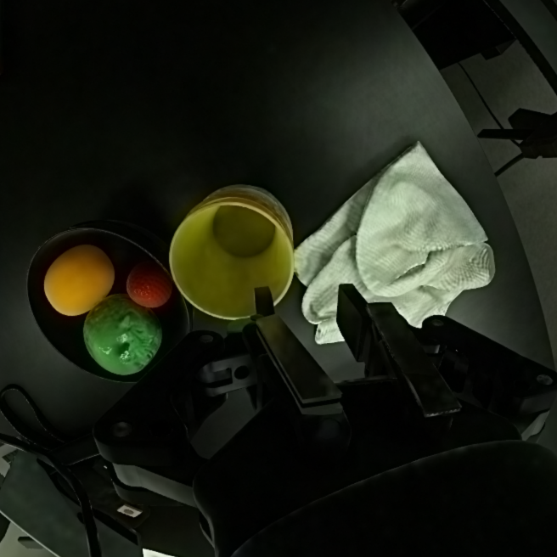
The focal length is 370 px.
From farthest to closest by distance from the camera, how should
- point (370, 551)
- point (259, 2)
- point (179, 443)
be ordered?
point (259, 2) → point (179, 443) → point (370, 551)

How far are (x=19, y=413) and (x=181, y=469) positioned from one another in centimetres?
60.8

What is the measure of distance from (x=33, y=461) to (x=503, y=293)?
74.3 centimetres

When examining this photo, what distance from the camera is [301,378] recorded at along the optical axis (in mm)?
86

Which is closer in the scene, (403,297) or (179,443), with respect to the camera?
(179,443)

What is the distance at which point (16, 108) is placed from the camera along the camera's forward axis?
31.0 cm

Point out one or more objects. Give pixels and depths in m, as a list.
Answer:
- red toy strawberry [153, 285]: 0.314 m

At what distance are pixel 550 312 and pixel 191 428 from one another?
155.8cm

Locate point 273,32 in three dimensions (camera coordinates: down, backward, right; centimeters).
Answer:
(-22.9, -28.8, 0.0)

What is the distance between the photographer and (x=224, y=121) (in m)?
0.320

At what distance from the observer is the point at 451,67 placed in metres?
0.901

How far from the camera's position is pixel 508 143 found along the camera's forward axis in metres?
0.974

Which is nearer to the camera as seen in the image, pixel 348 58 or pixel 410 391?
pixel 410 391

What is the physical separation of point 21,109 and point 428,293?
19.43 inches

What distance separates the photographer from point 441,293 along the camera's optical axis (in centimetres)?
36.0

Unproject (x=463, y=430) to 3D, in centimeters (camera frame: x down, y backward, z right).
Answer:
(3.9, -8.0, 4.8)

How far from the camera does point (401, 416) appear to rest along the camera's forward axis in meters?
0.088

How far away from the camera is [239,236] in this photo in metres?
0.295
